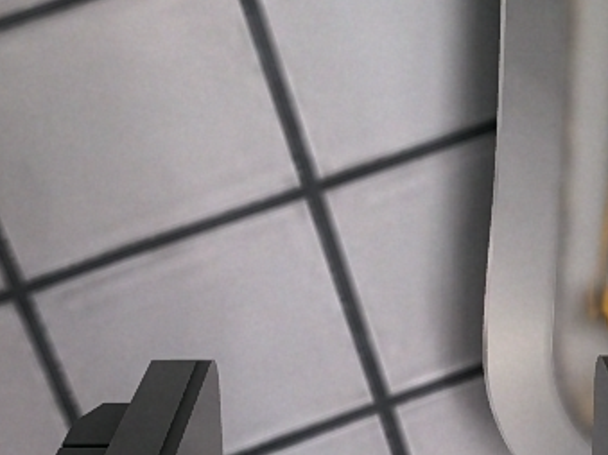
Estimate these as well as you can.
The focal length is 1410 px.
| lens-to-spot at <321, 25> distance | 209 millimeters |
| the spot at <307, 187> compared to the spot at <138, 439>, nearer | the spot at <138, 439> |
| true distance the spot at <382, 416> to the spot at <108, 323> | 47 millimeters |
